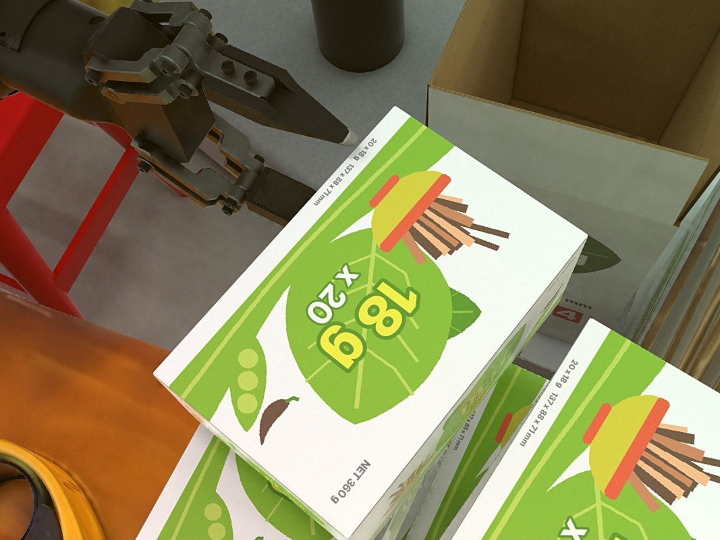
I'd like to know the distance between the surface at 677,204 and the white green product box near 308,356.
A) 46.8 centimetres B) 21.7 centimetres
A)
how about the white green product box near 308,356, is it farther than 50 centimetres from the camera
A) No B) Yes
A)
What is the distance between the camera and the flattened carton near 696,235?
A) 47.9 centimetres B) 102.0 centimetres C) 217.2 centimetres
B)
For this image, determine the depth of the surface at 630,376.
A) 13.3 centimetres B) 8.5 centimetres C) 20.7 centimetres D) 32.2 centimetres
D)
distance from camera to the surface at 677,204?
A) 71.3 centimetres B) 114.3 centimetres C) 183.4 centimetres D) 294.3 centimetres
A)
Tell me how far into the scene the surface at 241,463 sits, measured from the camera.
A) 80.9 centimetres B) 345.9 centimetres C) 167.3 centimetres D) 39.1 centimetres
D)
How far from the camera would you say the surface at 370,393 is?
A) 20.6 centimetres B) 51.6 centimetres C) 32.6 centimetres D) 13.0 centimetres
C)
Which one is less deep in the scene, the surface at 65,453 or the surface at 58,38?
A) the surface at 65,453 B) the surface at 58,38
B)
